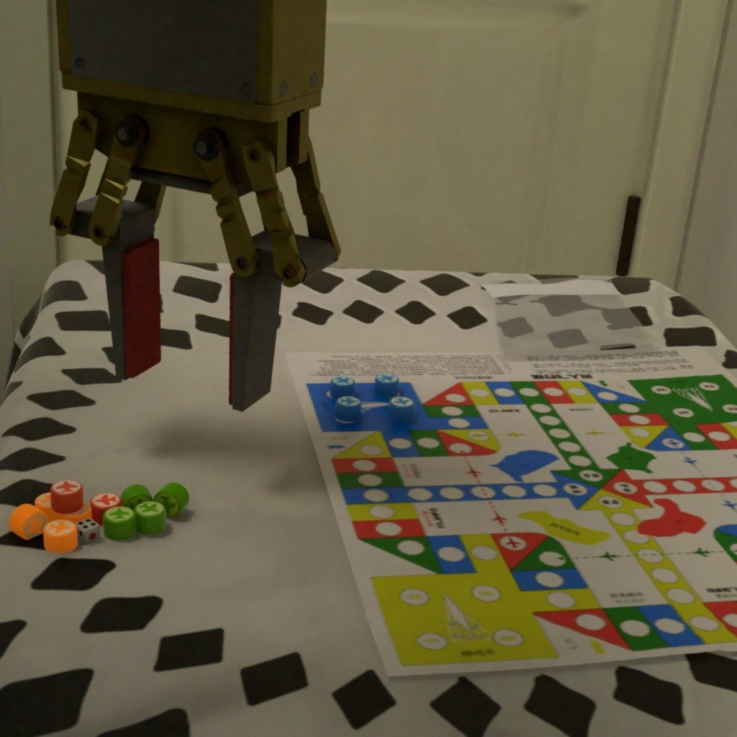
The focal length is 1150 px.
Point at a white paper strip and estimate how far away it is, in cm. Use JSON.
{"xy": [587, 288], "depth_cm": 72.1}
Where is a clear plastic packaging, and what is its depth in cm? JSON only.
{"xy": [584, 329], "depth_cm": 66.9}
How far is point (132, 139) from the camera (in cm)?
43.0
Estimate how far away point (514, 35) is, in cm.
149.8
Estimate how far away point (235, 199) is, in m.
0.42
